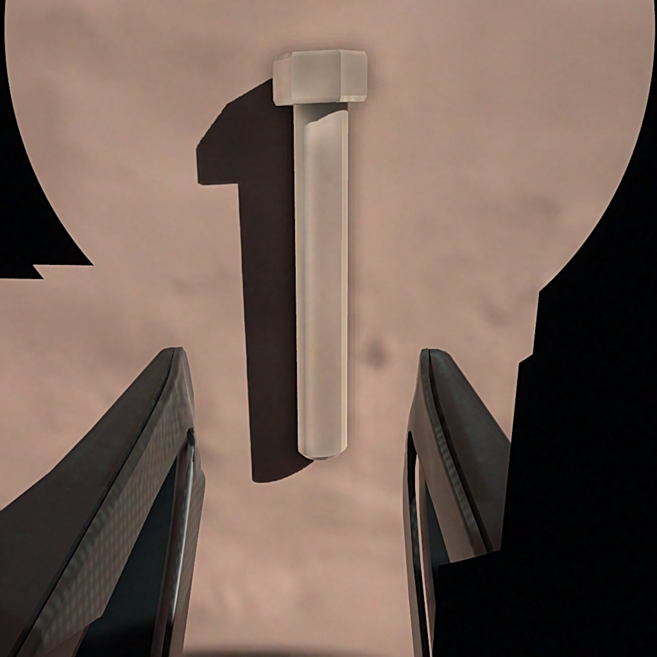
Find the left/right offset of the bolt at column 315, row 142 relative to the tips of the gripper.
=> right by 0.2cm
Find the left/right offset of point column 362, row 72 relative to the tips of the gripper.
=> right by 1.1cm
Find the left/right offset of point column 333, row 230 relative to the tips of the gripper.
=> right by 0.5cm
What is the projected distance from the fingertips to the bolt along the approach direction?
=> 4.6cm
